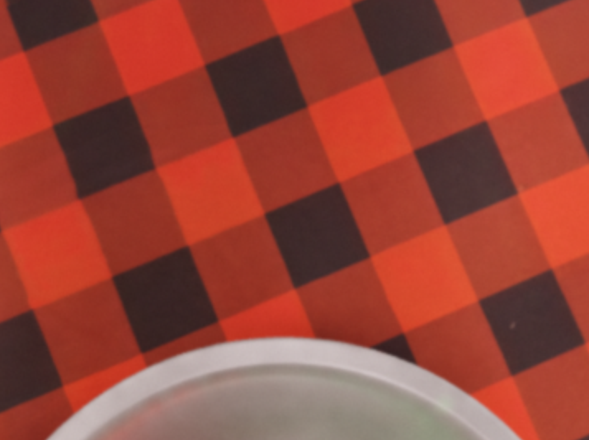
Input: How far from the surface at (x=65, y=343) is the surface at (x=472, y=43)? I need it in inches. A rough figure will do.
Output: 10 in.
Input: Where along the depth axis is the surface at (x=65, y=343), counting from the camera? I need it in inches. A rough figure will do.
Output: 7 in.
Input: Checking: how far is the surface at (x=418, y=416) from the surface at (x=466, y=239)? I need it in inches. A rough figure will do.
Output: 4 in.
